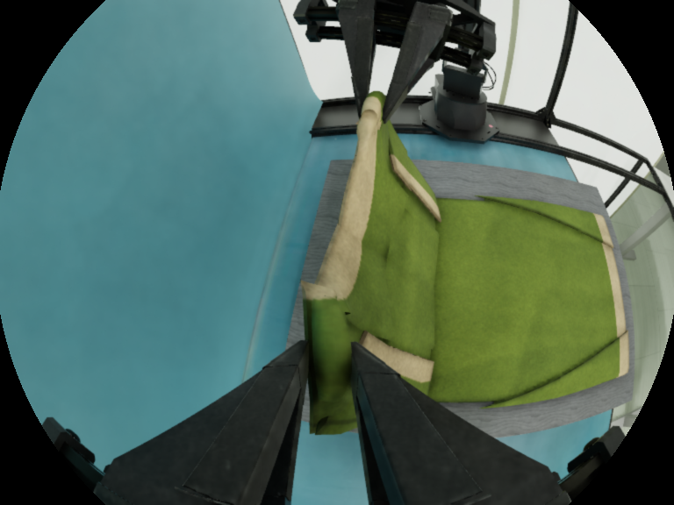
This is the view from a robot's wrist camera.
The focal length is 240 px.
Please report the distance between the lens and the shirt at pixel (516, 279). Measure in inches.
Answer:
Approximately 8.4 inches.
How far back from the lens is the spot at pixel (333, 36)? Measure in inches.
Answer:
Roughly 5.7 inches.
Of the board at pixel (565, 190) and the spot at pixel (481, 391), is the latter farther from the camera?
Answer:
no
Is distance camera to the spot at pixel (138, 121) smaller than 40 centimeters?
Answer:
yes
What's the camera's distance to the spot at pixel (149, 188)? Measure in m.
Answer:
The spot at pixel (149, 188) sits about 0.199 meters away.
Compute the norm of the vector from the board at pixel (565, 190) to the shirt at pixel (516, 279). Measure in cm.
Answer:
~21.0 centimeters
